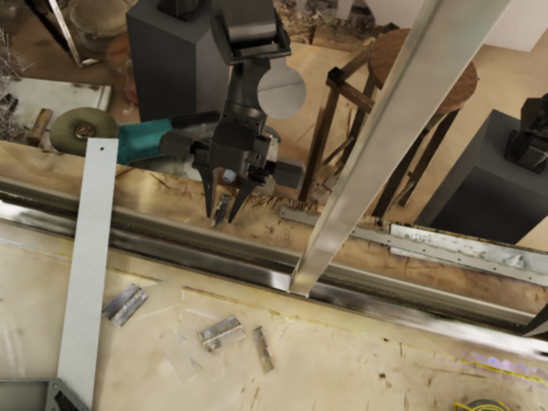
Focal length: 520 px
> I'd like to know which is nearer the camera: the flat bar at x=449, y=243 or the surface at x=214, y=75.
the flat bar at x=449, y=243
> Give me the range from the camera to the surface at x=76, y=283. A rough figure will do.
24 inches
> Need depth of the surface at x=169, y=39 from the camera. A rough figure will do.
36 inches
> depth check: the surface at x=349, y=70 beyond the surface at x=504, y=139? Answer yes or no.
yes
